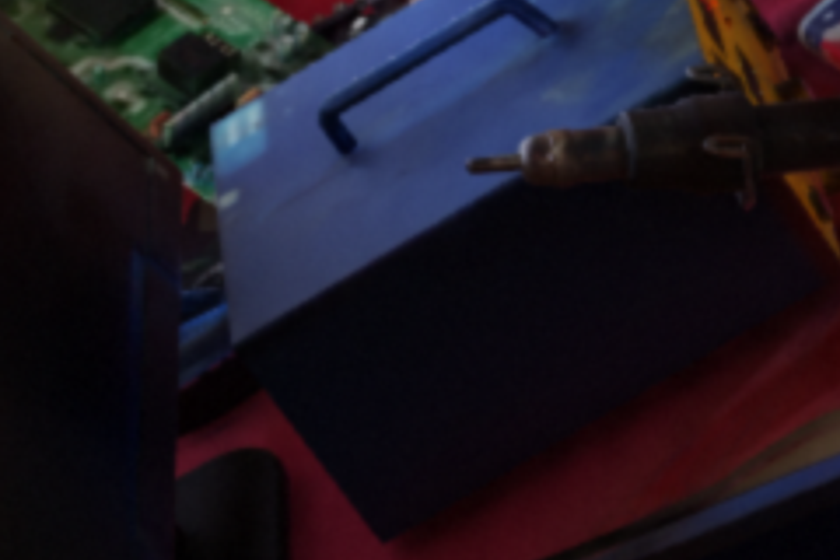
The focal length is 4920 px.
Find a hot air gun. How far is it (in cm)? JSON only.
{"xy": [544, 159], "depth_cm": 210.3}
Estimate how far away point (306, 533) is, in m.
2.301
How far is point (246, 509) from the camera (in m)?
2.321
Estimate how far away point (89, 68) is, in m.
2.577
